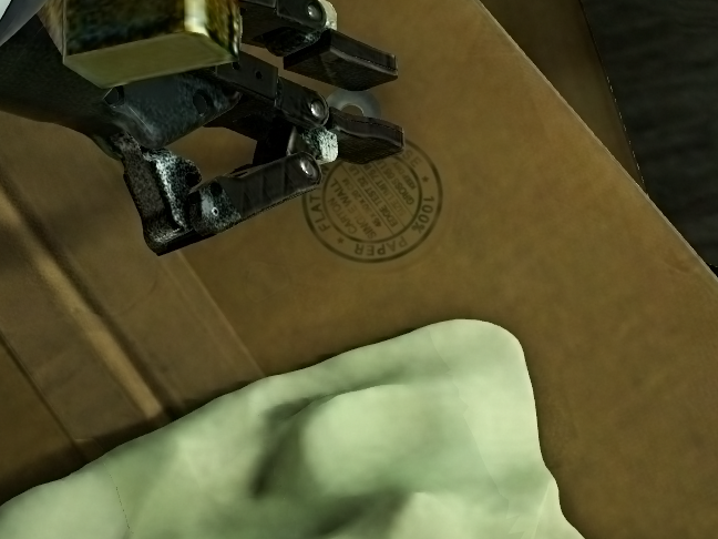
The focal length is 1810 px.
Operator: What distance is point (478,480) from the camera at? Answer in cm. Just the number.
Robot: 57.4
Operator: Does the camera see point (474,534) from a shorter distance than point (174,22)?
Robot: no
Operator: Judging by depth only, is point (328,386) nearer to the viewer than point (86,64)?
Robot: no
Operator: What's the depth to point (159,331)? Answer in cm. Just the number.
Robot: 61.8
